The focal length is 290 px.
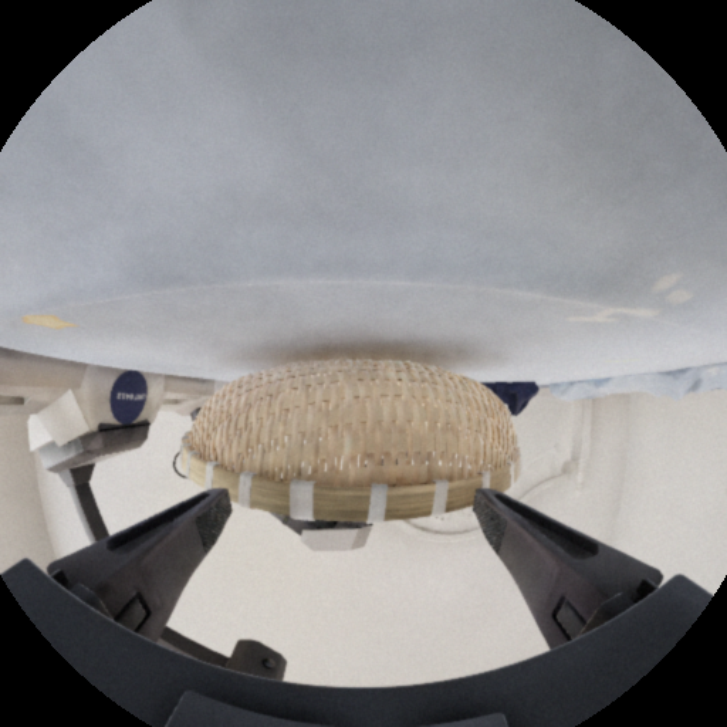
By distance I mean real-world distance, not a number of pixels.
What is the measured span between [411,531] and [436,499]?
1.17m

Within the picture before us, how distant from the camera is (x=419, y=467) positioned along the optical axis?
112mm

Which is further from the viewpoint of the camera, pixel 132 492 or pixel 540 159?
pixel 132 492

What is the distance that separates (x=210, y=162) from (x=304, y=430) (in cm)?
10.6

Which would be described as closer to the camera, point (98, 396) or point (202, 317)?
point (202, 317)

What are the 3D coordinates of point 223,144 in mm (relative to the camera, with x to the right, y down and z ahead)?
(-16, -25, 23)

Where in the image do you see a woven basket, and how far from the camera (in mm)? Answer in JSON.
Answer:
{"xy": [358, 423], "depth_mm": 118}

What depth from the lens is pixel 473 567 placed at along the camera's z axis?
1.14 metres

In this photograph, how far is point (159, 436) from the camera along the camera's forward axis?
1.17m

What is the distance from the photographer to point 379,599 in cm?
110.4

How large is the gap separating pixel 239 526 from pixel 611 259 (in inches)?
58.57

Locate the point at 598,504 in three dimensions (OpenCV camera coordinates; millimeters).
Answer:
(1404, 844, 1181)

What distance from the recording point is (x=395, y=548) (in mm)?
1143

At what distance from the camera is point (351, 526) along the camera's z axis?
51.9 cm

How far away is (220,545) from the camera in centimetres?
111.2

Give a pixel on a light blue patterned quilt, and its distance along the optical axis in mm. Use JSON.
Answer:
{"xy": [682, 378], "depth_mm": 297}

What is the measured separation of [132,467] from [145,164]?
68.64 inches

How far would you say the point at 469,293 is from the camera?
2.90 inches

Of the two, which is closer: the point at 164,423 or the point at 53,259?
the point at 53,259
